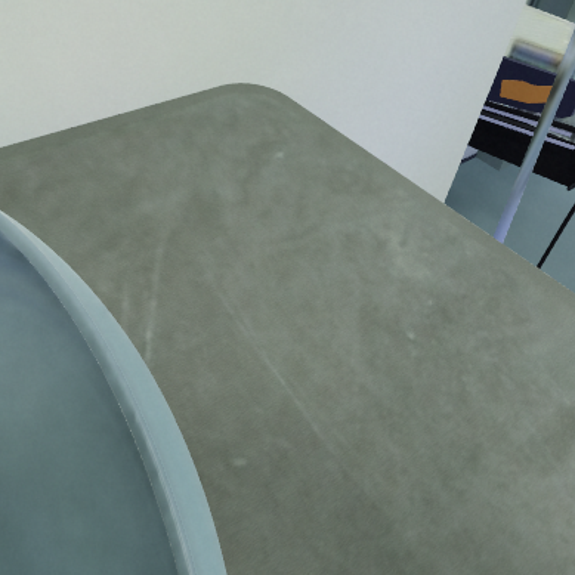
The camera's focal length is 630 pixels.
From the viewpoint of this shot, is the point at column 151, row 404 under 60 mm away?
No.

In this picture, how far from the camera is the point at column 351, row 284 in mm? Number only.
538

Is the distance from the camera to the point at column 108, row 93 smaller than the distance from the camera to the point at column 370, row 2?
Yes.

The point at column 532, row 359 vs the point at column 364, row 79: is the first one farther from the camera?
No.

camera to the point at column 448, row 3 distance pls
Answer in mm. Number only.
992

